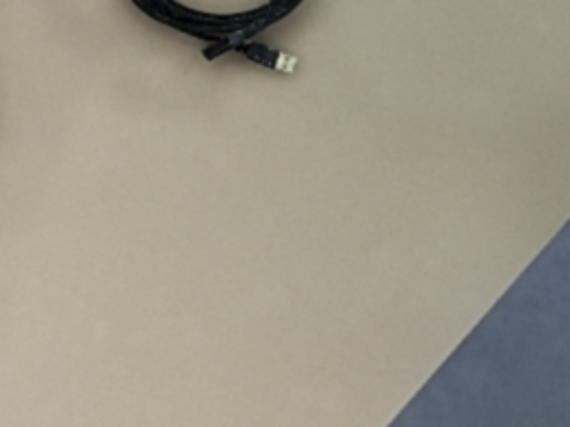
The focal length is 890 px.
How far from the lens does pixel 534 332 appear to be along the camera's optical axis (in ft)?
4.93

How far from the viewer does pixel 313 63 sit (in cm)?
65.9

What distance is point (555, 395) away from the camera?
1479 mm

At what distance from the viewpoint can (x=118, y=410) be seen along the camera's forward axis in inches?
23.66

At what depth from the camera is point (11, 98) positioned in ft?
2.11

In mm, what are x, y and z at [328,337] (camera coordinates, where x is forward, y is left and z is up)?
(616, -30, -82)

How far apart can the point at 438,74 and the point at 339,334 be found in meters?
0.21

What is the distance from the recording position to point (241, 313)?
2.025 ft

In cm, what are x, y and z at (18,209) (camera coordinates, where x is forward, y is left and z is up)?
(62.7, 18.2, 0.4)

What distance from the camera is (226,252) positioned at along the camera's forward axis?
2.053 feet

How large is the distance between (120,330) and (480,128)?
29.2 centimetres

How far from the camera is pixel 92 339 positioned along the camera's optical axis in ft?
2.00

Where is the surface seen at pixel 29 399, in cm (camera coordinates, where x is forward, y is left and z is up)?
(60.1, 16.2, -11.7)

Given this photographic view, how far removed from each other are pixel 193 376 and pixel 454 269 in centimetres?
19.1

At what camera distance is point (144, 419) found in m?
0.60
